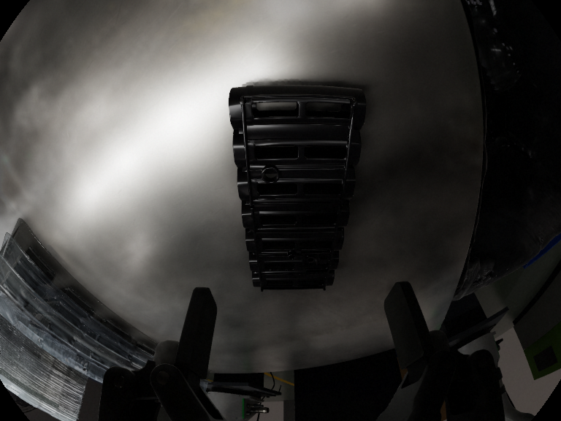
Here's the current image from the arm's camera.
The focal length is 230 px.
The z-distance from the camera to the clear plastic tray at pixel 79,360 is 18.5 centimeters.
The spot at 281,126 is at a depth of 10.1 centimeters.
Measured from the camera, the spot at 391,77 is 10.1 centimeters away.
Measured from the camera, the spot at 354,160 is 11.0 centimeters away.
